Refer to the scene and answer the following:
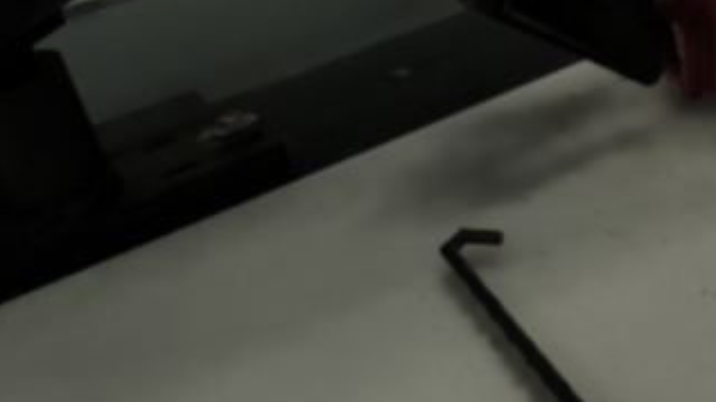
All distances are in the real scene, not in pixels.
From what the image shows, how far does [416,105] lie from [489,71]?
45 millimetres

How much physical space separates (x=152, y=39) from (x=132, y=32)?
0.042 metres

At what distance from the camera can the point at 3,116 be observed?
0.361m

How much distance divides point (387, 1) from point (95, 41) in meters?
0.237

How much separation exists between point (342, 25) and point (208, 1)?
200 mm

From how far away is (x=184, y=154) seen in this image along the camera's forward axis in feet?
1.372

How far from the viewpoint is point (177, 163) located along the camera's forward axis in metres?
0.410

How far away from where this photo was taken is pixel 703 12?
34.1 cm

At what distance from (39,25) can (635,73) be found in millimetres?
239

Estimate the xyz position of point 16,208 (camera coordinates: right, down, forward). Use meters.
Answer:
(-0.128, 0.003, 0.374)

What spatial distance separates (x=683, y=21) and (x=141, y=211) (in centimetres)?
23.0

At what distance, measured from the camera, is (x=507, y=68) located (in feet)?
1.485

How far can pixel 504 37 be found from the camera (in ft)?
1.621

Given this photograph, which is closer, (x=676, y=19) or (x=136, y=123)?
(x=676, y=19)

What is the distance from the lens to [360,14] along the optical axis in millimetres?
615

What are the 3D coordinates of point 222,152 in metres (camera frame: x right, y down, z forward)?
(-0.057, -0.021, 0.408)

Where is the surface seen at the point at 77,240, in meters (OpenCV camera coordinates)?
(-0.108, 0.015, 0.382)

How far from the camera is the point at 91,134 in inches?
15.51

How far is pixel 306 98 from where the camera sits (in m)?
0.484
